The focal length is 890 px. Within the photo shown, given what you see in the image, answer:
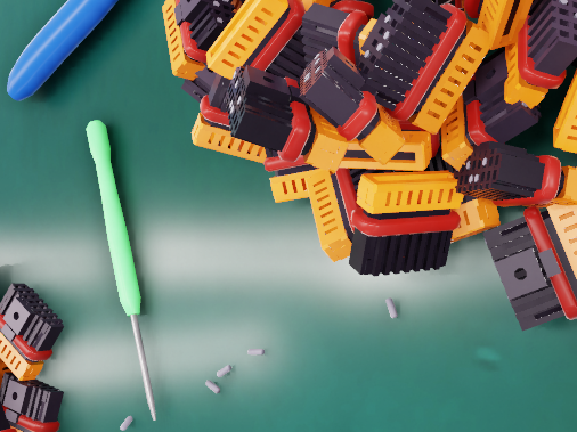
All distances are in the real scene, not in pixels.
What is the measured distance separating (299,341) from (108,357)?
102 millimetres

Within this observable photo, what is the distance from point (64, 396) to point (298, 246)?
0.144 m

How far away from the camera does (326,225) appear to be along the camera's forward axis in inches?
11.45

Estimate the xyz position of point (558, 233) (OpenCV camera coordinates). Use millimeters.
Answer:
(81, 5, 263)

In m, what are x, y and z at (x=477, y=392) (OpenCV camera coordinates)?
(0.062, 0.058, 0.289)

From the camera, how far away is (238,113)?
9.39 inches

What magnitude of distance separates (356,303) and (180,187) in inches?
3.83

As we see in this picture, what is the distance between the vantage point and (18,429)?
0.406 meters

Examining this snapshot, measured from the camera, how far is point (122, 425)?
37.6 cm

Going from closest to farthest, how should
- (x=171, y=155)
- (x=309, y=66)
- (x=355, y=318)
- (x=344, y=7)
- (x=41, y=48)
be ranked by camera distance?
(x=309, y=66) < (x=344, y=7) < (x=355, y=318) < (x=171, y=155) < (x=41, y=48)

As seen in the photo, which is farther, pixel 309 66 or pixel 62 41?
pixel 62 41

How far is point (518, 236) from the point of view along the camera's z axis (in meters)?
0.265

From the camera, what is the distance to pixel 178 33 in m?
0.331

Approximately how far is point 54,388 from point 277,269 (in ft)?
0.444

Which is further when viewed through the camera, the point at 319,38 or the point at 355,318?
the point at 355,318

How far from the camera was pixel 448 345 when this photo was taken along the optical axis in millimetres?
296

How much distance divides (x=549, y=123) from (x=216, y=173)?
13.9cm

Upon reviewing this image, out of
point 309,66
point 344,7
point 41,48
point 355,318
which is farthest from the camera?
point 41,48

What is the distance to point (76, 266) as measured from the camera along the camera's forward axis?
0.406m

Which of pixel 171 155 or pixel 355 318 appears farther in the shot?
pixel 171 155

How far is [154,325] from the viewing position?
0.376m

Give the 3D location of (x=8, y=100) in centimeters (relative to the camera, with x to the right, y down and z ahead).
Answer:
(-13.6, -5.6, 44.1)

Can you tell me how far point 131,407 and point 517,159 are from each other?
0.696ft
